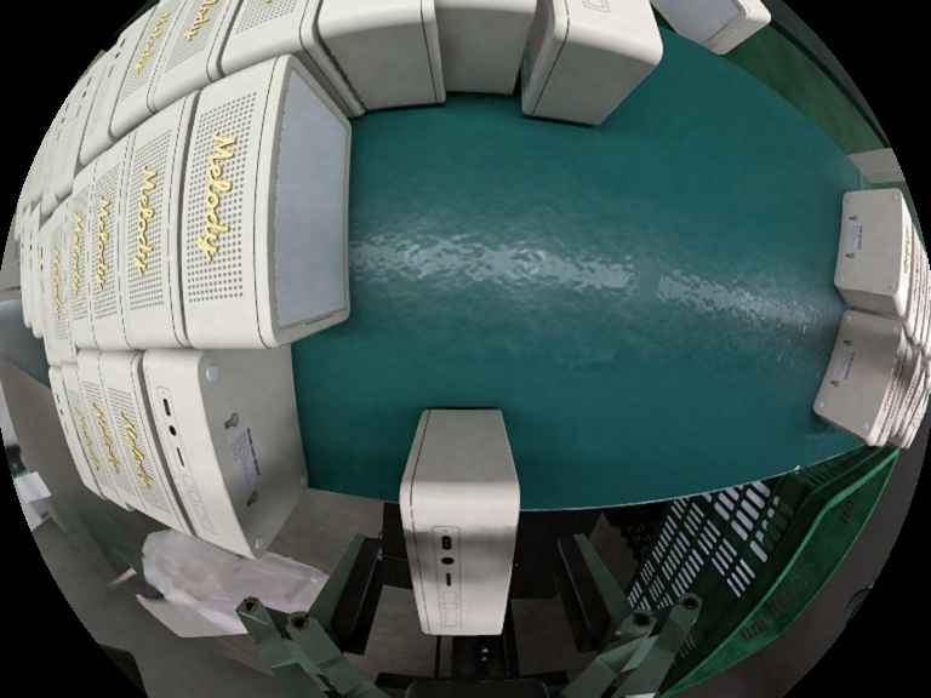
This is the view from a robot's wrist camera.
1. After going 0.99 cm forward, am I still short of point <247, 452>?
yes
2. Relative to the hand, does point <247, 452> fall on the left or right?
left
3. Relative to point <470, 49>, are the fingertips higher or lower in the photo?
lower
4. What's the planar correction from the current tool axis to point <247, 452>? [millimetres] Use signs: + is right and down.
(-132, -26)
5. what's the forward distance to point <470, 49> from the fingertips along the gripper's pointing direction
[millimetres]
17
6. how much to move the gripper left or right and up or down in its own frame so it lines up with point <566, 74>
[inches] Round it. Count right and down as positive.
(2, -9)
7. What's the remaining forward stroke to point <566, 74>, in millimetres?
12
